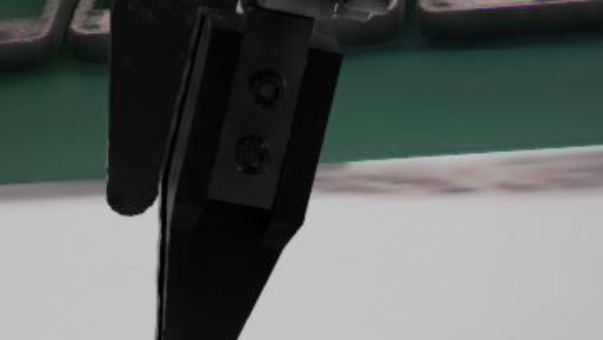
the spot at pixel (32, 134) range from camera: 926 mm
the spot at pixel (95, 57) compared to the spot at pixel (205, 12), nearer: the spot at pixel (205, 12)
range the spot at pixel (473, 92) to the spot at pixel (20, 119): 100 mm
lens-to-spot at pixel (417, 4) distance: 968 mm
